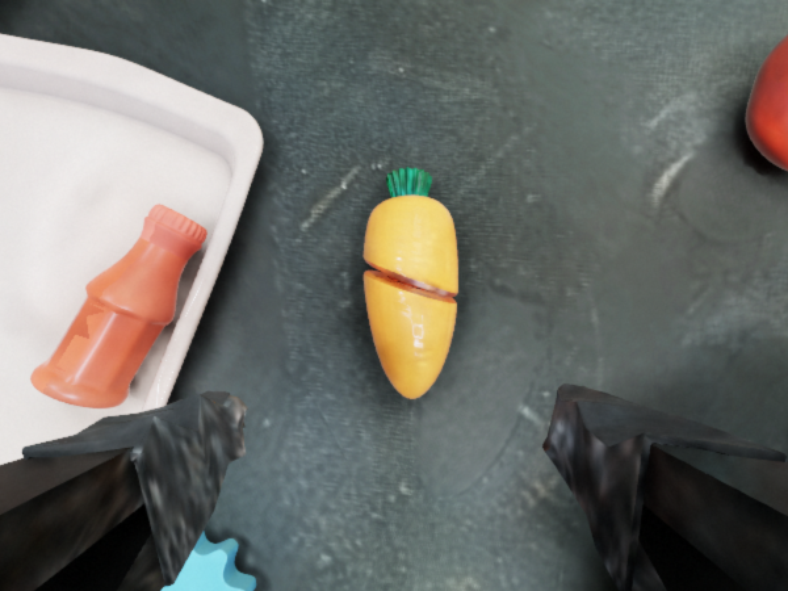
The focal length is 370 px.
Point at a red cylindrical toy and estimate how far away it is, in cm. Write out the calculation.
Position in the image: (101, 332)
Edge pixels: (68, 404), (184, 215)
Size in pixels = √((184 - 68)² + (404 - 215)²) = 222 px
True size ≈ 7.3 cm
Depth = focal length · true size / size in pixels = 370 · 7.3 / 222 = 12.2 cm
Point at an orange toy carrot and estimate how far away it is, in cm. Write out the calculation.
Position in the image: (395, 229)
Edge pixels: (366, 231), (455, 231)
Size in pixels = 455 - 366 = 89 px
True size ≈ 3.1 cm
Depth = focal length · true size / size in pixels = 370 · 3.1 / 89 = 12.9 cm
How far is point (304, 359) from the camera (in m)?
0.152
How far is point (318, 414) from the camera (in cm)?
14.9
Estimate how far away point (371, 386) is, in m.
0.150
